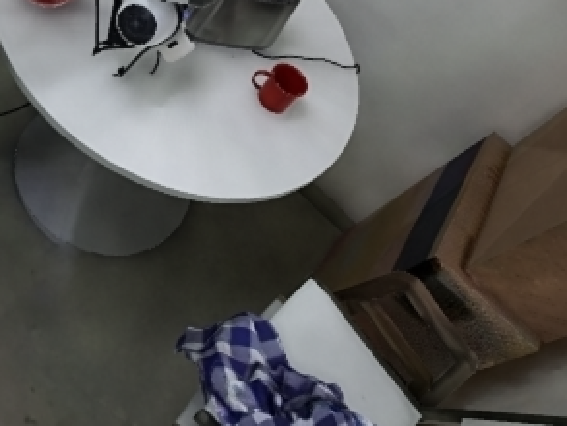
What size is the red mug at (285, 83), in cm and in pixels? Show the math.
Real size: about 11.7 cm
Endpoints: (257, 98), (303, 75)
Size in the image = sqrt((303 - 257)^2 + (98 - 75)^2) = 51 px
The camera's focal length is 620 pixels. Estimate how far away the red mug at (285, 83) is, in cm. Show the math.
Depth = focal length * real size / size in the image = 620 * 11.7 / 51 = 142.2 cm
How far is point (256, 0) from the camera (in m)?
1.332
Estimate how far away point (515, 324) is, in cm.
140.3
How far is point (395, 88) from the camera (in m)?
1.871
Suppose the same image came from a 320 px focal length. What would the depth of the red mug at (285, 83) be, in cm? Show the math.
Depth = focal length * real size / size in the image = 320 * 11.7 / 51 = 73.4 cm
